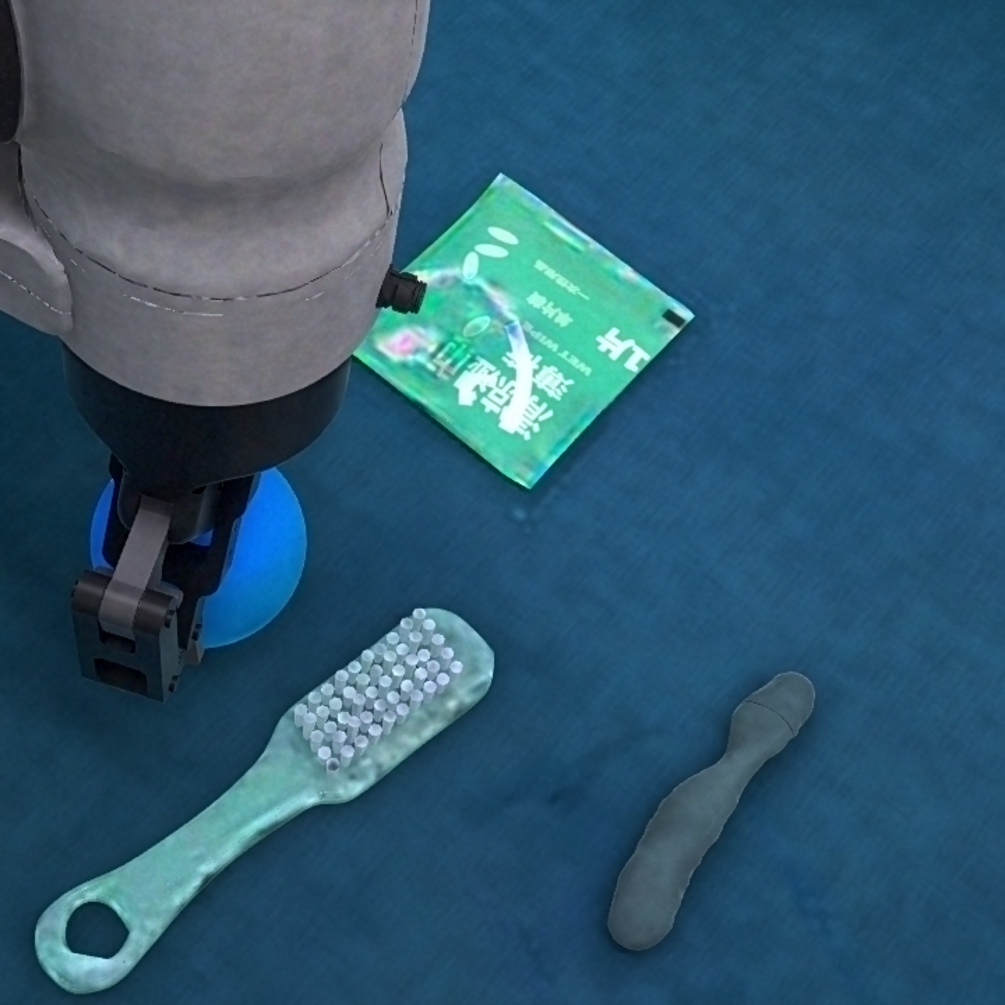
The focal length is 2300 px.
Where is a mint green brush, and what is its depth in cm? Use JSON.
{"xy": [420, 694], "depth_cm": 71.5}
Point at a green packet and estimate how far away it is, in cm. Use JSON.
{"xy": [490, 360], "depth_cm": 79.6}
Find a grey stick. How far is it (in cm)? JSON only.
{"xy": [691, 808], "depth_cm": 71.2}
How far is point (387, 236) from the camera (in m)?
0.541
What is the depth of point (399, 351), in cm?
79.2
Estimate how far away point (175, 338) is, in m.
0.527
